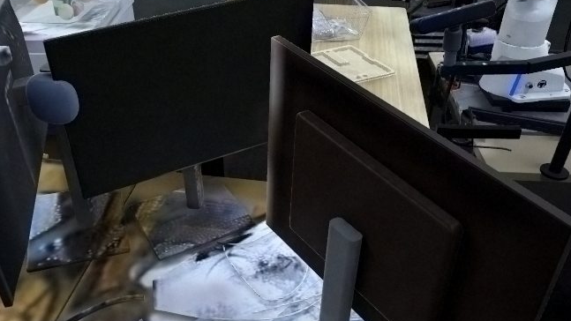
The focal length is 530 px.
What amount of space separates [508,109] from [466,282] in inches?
40.82

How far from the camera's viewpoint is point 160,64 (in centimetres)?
94.1

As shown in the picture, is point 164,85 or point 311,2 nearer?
point 164,85

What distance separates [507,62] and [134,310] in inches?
34.04

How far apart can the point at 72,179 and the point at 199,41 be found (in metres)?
0.42

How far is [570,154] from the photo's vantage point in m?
1.38

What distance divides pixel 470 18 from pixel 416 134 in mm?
522

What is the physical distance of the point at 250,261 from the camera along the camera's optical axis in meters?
1.12

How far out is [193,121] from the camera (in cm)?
104.7

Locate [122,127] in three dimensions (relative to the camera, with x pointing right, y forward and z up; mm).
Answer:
(-306, 963, 62)

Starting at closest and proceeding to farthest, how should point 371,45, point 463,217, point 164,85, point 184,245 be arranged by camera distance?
point 463,217, point 164,85, point 184,245, point 371,45

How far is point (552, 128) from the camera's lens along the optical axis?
1.43 meters

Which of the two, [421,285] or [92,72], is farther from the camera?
[92,72]

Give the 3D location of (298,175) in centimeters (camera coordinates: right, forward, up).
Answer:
(1.8, 79.1, -2.3)

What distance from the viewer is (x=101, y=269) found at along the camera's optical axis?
108.7cm

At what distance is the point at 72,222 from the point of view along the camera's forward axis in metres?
1.19

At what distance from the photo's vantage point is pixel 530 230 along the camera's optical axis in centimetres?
52.6
